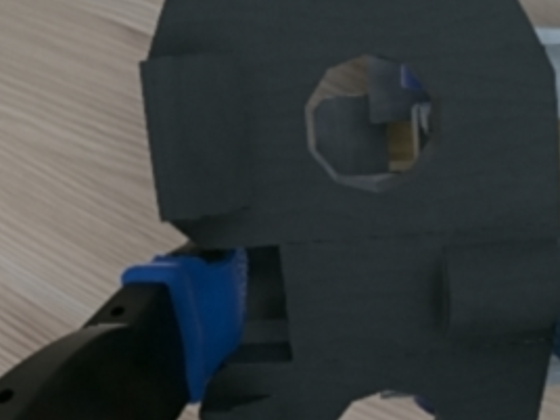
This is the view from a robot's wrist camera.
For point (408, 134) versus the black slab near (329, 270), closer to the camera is the black slab near (329, 270).
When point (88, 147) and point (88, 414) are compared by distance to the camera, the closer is point (88, 414).
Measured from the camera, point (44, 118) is 218 mm away.
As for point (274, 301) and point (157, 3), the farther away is point (157, 3).
